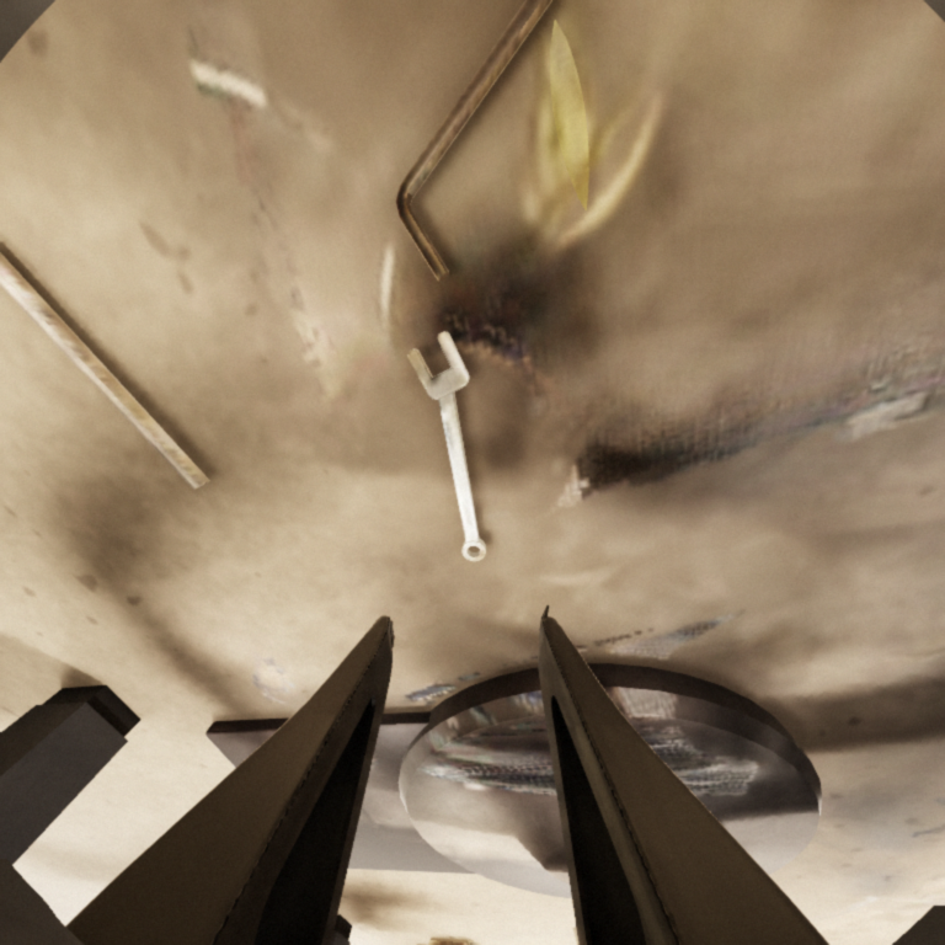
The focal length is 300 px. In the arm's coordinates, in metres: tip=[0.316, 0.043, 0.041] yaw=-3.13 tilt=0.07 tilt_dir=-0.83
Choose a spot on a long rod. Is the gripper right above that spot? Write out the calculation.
Long rod: pixel (41, 311)
Spot straight below the gripper: (478, 519)
Gap right in the picture ≈ -0.180 m
Gap up in the picture ≈ 0.092 m
Picture right, in the arm's axes = (cos(yaw), sin(yaw)) = (cos(-3.13), sin(-3.13)) = (-1.000, -0.012)
Picture up, in the arm's axes = (-sin(yaw), cos(yaw)) = (0.012, -1.000)
Move = gap right × picture right + gap up × picture up = -0.180 × (-1.000, -0.012) + 0.092 × (0.012, -1.000) = (0.181, -0.090) m
Goal = tip + move = (0.316, 0.043) + (0.181, -0.090) = (0.497, -0.047) m
Length of the move = √(0.181² + (-0.090)²) = 0.202 m
Lined up (within 0.02 m)? 0.202 ≥ 0.02, so no
